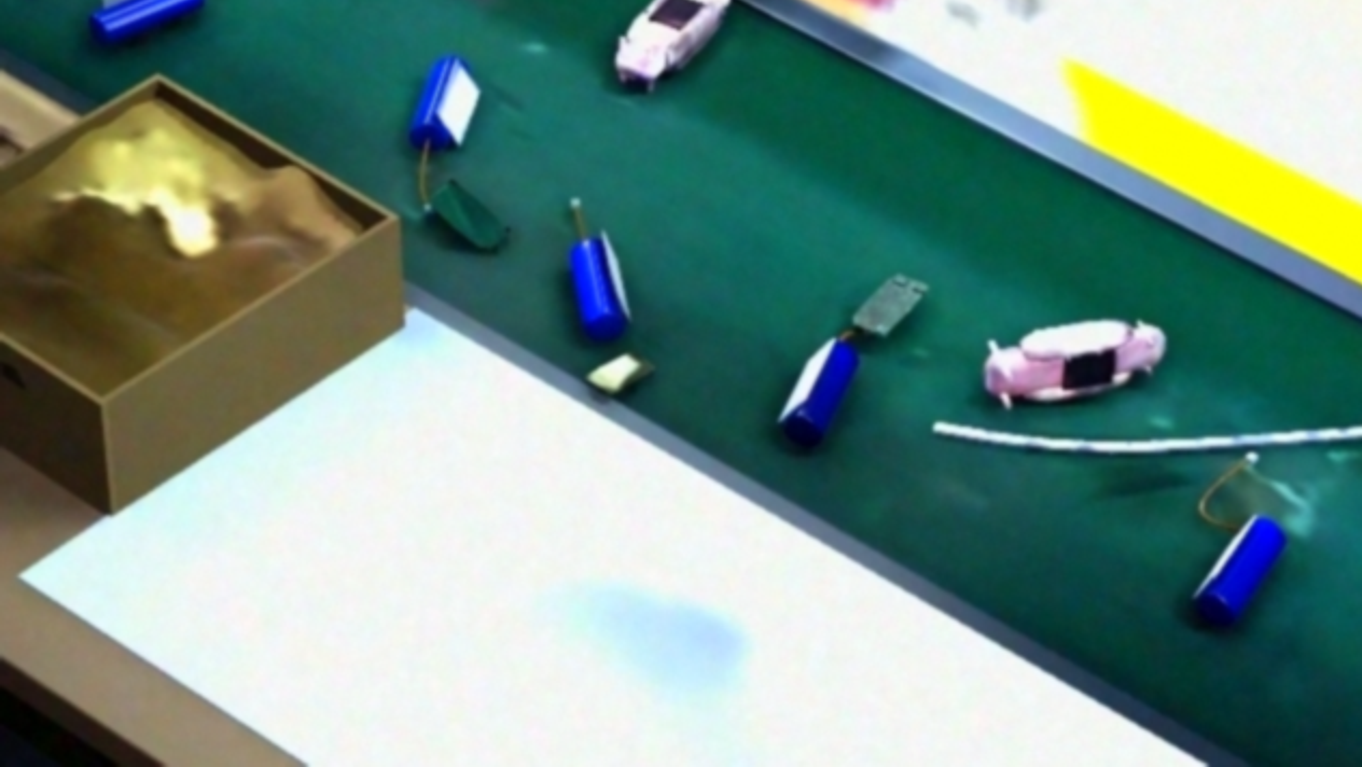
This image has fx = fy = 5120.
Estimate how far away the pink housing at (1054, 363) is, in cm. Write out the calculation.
Physical size ≈ 9.8 cm
Edges: (982, 376), (1165, 344)
Apparent size = √((1165 - 982)² + (376 - 344)²) = 186 px
Depth = focal length · physical size / apparent size = 5120 · 9.8 / 186 = 269.8 cm
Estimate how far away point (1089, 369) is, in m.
2.60
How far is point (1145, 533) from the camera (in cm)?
252.4
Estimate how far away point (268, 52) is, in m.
2.83
